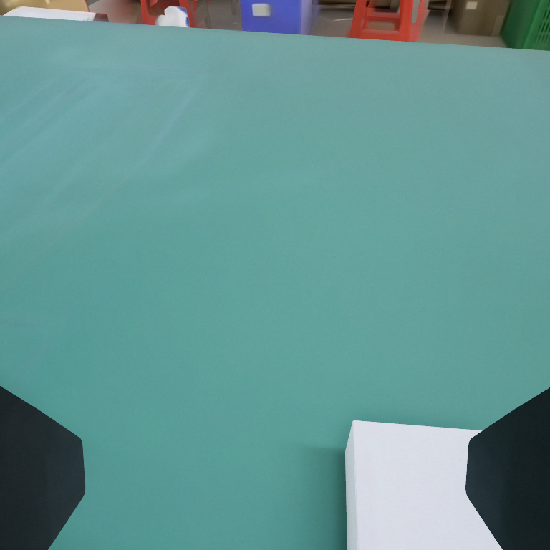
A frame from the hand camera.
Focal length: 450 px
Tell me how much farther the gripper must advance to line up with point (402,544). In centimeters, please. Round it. That'd be 5 centimeters.
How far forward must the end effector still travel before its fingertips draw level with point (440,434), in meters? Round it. Roughly 0.09 meters.
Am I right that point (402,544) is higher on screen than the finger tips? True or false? False.
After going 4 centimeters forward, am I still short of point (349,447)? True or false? true
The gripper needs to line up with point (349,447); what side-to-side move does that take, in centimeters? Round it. My estimate is 3 centimeters to the right.
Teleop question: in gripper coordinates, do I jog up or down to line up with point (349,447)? In the end effector's frame, the vertical direction toward point (349,447) is down.
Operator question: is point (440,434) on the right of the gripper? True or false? true
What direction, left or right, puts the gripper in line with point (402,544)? Right, that's it.
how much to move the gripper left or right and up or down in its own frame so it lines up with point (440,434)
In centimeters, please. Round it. Move 7 centimeters to the right and 4 centimeters down.
